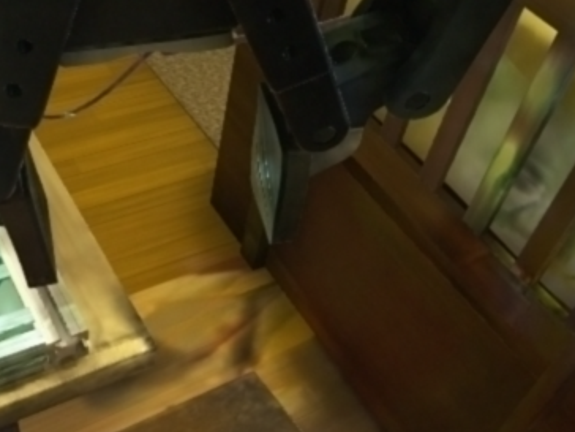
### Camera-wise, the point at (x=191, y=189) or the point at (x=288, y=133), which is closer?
The point at (x=288, y=133)

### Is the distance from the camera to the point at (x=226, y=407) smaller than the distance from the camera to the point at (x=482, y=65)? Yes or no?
Yes

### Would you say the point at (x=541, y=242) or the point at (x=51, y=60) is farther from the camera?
The point at (x=541, y=242)

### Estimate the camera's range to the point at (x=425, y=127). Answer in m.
1.167 m

